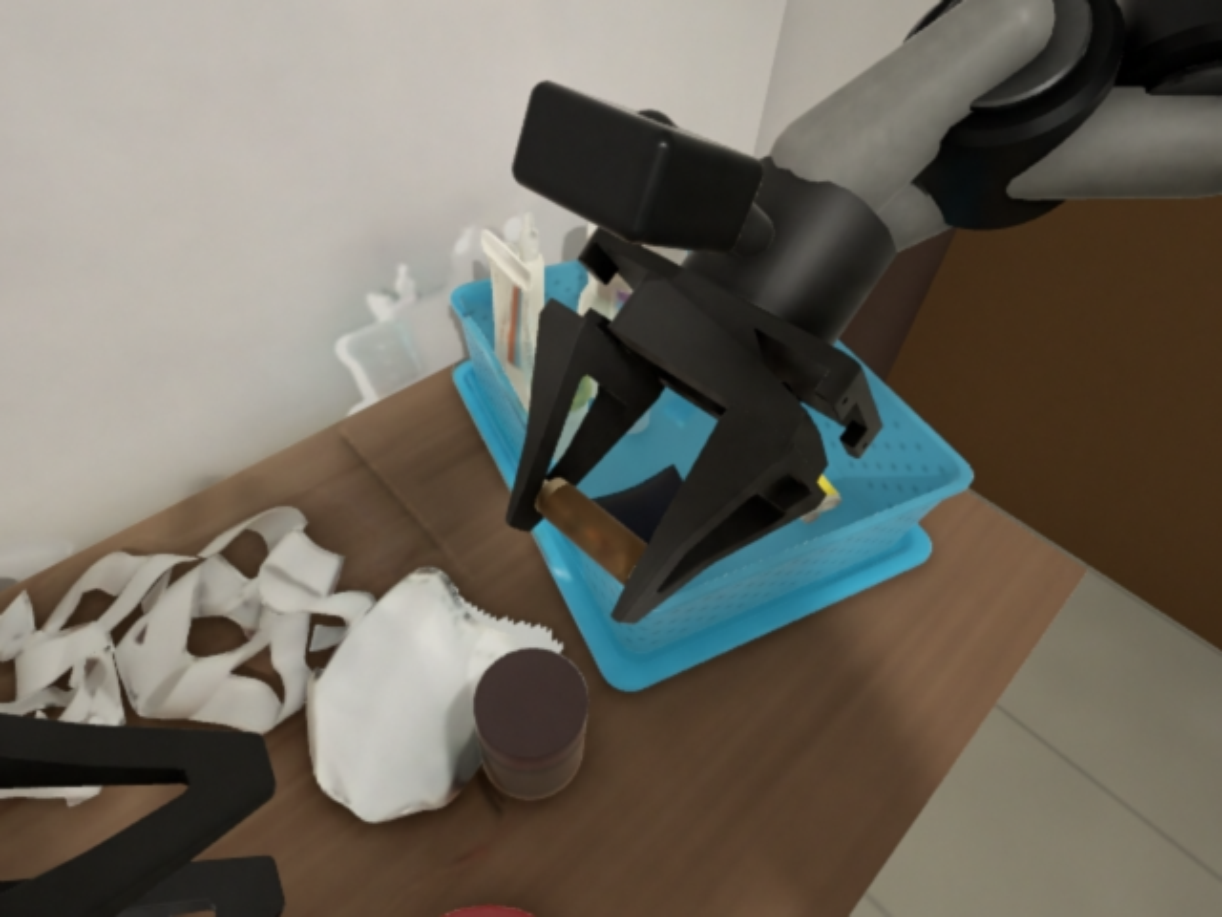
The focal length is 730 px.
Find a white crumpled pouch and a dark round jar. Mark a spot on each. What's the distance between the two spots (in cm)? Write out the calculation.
White crumpled pouch: pixel (424, 723), depth: about 36.8 cm
Dark round jar: pixel (527, 789), depth: about 35.5 cm
Difference across the image: about 6.0 cm
Depth difference = 36.8 - 35.5 = 1.3 cm
Total distance = sqrt(difference across the image^2 + depth difference^2) = sqrt(6.0^2 + 1.3^2) = 6.1 cm
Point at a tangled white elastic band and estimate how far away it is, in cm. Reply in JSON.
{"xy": [272, 595], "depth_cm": 40.9}
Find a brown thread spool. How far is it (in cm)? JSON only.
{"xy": [571, 518], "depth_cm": 24.8}
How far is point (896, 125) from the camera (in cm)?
20.3
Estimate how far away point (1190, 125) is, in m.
0.189
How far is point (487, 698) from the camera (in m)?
0.339
